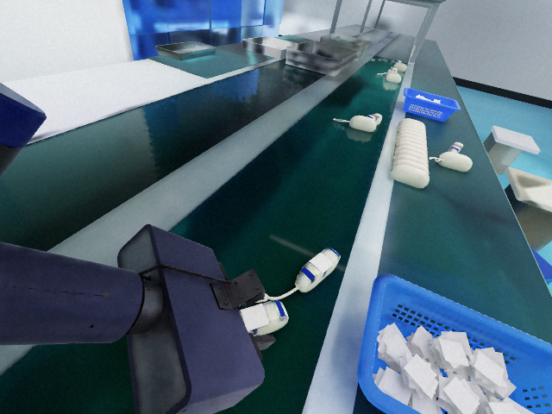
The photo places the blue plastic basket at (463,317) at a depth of 32.1 cm.
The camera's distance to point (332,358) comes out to 32.1 cm.
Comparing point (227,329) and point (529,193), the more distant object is point (529,193).
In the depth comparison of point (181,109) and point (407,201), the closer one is point (407,201).
